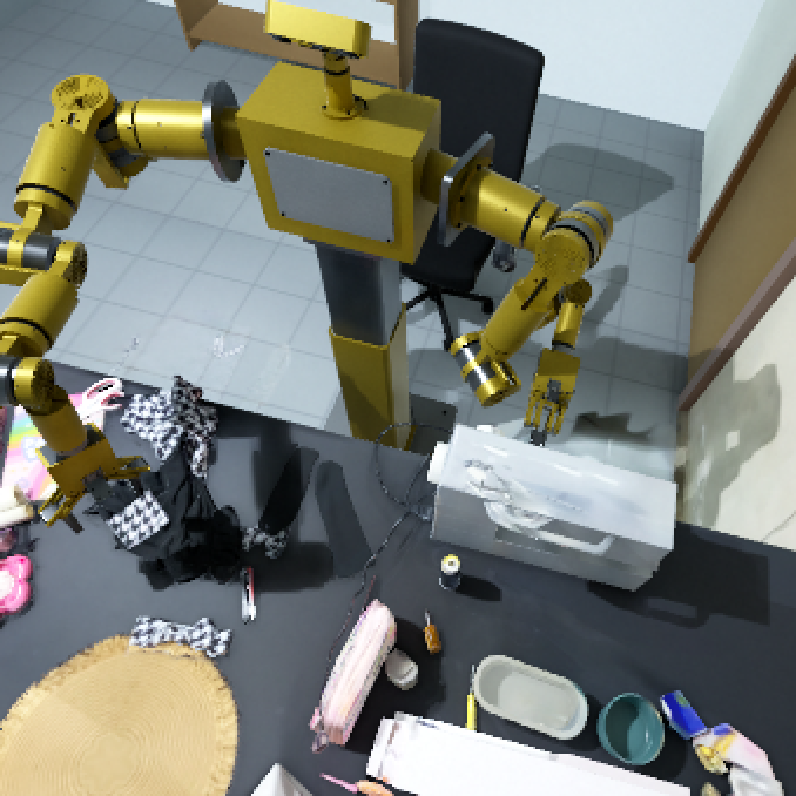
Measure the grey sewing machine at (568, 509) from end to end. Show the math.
Real span ~ 41.2 cm
Opposite edges: (430, 474), (673, 537)
Span in pixels = sqrt((673 - 430)**2 + (537 - 474)**2) = 251 px
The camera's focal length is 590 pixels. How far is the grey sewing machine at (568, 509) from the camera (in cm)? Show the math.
Depth = focal length * real span / span in pixels = 590 * 41.2 / 251 = 96.8 cm
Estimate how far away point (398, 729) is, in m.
0.912
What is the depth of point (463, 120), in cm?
206.6
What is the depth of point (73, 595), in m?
1.076
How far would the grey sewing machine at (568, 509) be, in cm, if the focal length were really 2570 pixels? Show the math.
Depth = focal length * real span / span in pixels = 2570 * 41.2 / 251 = 421.8 cm
